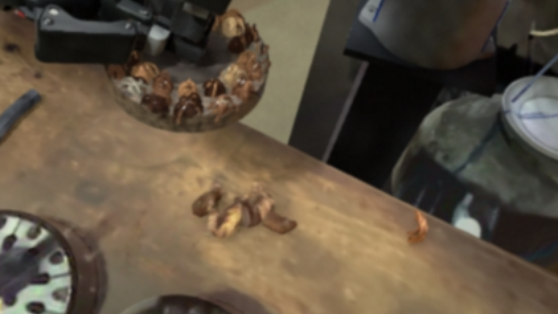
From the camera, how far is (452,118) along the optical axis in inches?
44.29

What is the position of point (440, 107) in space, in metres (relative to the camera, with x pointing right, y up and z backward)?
(0.355, 0.110, -1.197)

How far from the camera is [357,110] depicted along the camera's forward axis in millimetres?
871

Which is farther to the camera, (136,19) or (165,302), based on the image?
(165,302)

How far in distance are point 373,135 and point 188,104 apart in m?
0.62

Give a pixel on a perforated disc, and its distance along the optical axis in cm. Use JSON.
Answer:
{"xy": [13, 268], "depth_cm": 40.9}

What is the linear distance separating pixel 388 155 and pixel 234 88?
24.81 inches

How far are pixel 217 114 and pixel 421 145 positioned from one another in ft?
2.87

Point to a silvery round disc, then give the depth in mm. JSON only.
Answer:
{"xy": [548, 117], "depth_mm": 1059}

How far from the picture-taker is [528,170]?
1.02 meters

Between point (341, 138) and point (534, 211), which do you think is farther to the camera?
point (534, 211)

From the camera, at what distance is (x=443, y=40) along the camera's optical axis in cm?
68.2

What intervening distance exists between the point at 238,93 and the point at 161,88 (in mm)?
52

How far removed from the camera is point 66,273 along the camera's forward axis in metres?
0.42

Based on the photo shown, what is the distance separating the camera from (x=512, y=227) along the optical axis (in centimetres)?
102.3

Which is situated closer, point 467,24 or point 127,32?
point 127,32

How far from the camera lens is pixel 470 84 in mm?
704

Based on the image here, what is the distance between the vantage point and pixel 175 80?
0.34 meters

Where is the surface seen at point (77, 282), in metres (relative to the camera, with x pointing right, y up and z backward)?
(-0.171, -0.107, -0.416)
